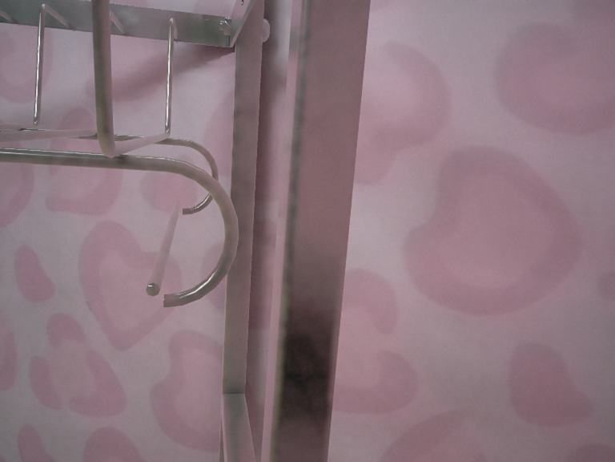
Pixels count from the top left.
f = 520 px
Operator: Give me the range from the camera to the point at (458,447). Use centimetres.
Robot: The point at (458,447) sits about 24.2 cm away.
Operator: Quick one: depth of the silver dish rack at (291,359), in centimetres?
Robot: Looks like 9.4 cm.
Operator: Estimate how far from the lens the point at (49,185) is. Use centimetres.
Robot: It's roughly 31.4 cm from the lens.
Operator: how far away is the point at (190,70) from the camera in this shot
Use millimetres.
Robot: The point at (190,70) sits about 266 mm away.
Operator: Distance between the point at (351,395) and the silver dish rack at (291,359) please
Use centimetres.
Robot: It's about 17.6 cm.
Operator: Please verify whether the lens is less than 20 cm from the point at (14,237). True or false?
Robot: false
